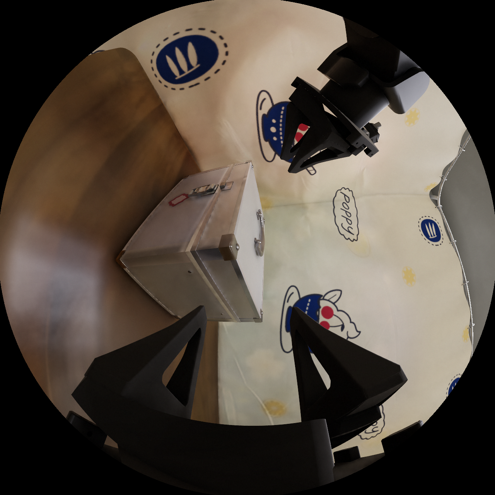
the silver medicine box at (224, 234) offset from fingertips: 0.9 inches left, then 1.3 inches up, then 2.4 inches forward.
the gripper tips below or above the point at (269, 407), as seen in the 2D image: Above.
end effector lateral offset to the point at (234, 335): 1.6 inches left.
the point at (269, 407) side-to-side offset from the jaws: 2.1 inches right.
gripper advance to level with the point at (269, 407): 2.0 inches.
